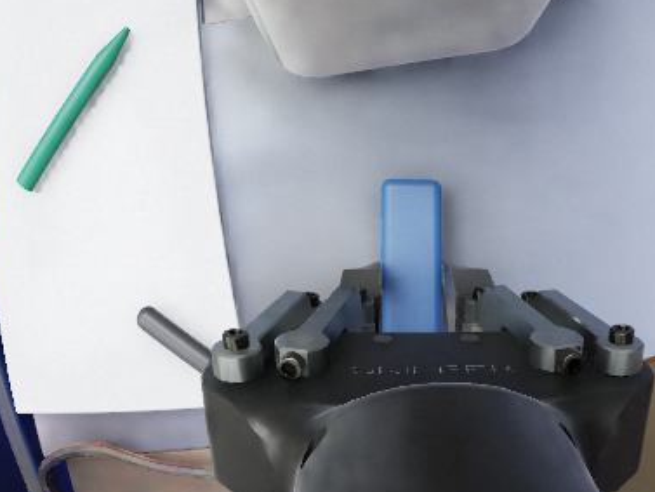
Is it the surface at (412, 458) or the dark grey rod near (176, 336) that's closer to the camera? the surface at (412, 458)
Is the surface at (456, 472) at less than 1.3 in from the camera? no
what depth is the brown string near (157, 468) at 9.5 in
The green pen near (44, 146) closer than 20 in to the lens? yes
